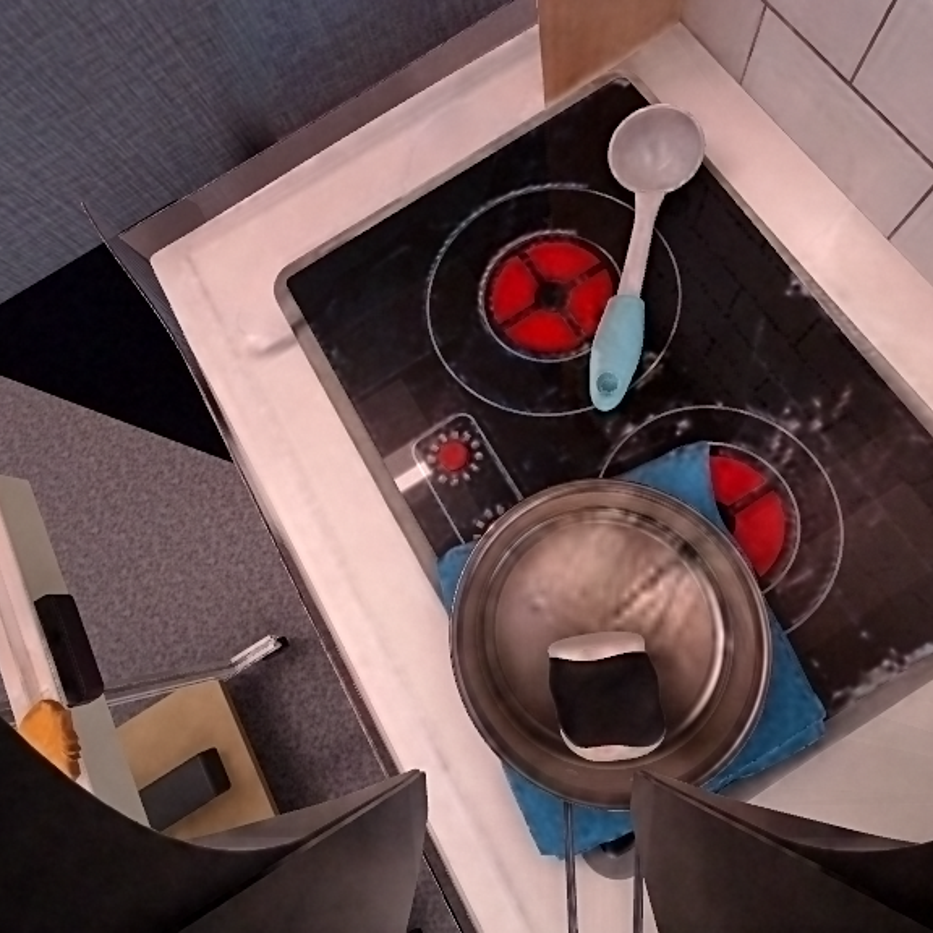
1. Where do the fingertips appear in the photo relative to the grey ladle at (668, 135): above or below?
below
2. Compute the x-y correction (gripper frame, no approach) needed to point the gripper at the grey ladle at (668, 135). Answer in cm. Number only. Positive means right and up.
6.2, 15.5
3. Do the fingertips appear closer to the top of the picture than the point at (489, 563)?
no
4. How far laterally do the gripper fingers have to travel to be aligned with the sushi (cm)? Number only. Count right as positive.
2.1
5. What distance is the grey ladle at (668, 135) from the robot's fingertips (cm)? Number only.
24.7
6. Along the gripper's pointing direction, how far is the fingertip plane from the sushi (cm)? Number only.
5.0
